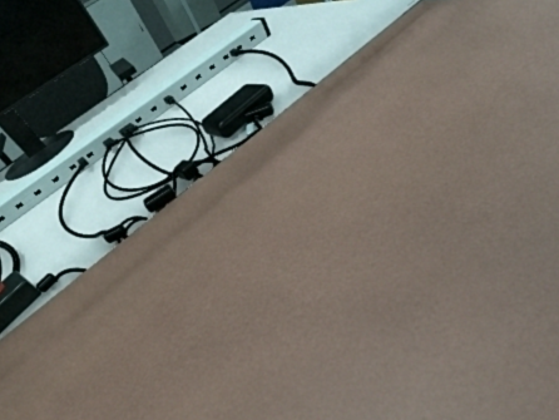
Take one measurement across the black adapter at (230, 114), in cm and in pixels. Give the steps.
Real span ~ 12.9 cm
Opposite edges: (203, 129), (273, 92)
Span in pixels = sqrt((273 - 203)**2 + (129 - 92)**2) = 79 px
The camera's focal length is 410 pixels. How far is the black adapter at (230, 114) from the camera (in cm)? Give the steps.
Distance = focal length * real span / span in pixels = 410 * 12.9 / 79 = 66.9 cm
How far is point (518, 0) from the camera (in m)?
0.569
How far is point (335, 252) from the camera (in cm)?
37.6
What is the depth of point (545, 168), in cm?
34.5
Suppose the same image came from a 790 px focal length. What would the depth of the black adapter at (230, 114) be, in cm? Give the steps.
Distance = focal length * real span / span in pixels = 790 * 12.9 / 79 = 129.0 cm
